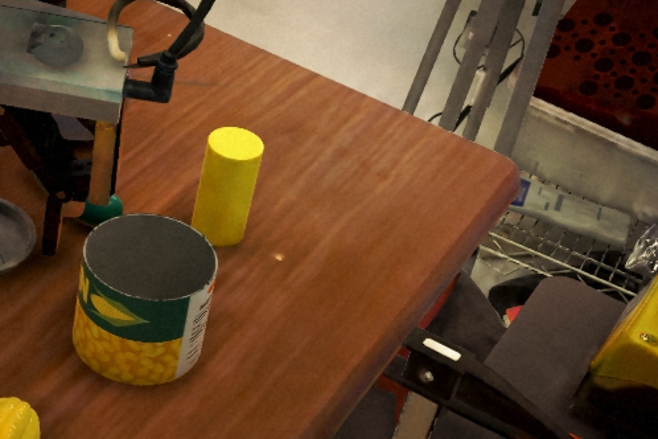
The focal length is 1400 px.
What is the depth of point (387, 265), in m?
0.777
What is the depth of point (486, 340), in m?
1.529
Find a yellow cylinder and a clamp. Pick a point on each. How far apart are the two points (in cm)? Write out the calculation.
Yellow cylinder: pixel (233, 146), depth ≈ 73.9 cm
Clamp: pixel (452, 382), depth ≈ 66.9 cm
Difference across the image ≈ 15.5 cm
Depth difference = 73.9 - 66.9 = 7.0 cm
Distance = sqrt(difference across the image^2 + depth difference^2) = sqrt(15.5^2 + 7.0^2) = 17.0 cm
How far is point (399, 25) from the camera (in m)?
2.596
